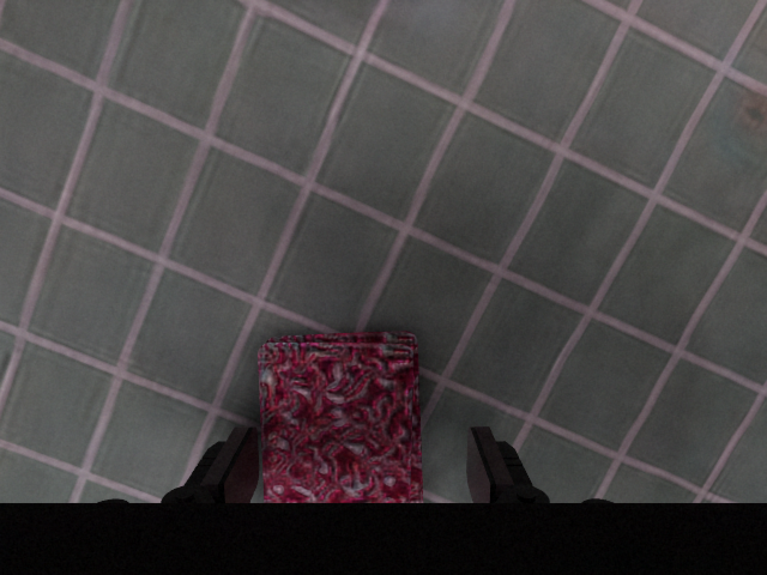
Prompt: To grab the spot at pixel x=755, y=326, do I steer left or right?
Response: right

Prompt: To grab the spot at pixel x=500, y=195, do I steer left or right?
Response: right

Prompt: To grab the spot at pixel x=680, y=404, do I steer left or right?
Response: right

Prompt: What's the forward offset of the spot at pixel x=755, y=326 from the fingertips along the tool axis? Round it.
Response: Close to 2 cm.

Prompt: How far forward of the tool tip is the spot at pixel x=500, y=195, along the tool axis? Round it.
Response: 2 cm forward.

